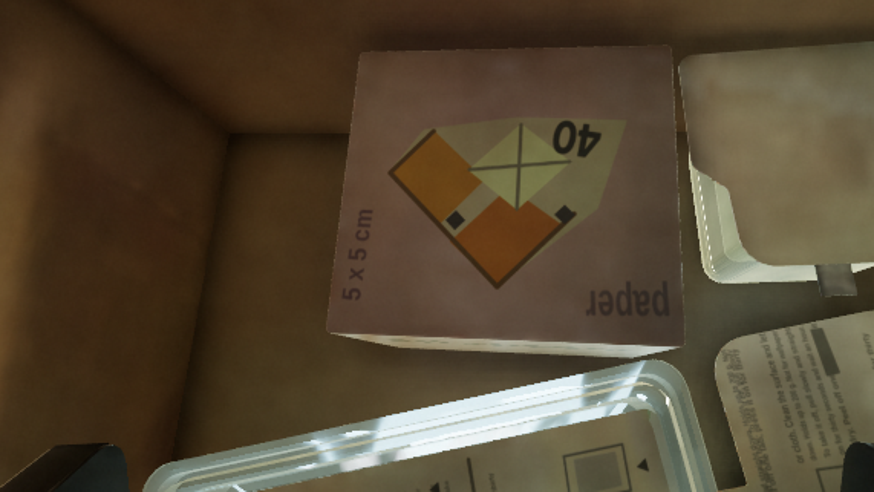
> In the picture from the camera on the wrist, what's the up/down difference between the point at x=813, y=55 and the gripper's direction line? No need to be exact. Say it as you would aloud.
Up: two inches.
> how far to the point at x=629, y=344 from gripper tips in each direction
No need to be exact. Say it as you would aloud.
Right: one inch, up: zero inches, forward: one inch.
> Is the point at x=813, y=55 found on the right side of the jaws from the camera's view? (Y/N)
Y.
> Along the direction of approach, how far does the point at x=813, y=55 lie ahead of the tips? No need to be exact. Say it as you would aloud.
Two inches.
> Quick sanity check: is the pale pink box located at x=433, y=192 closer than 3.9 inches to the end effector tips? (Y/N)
Y.
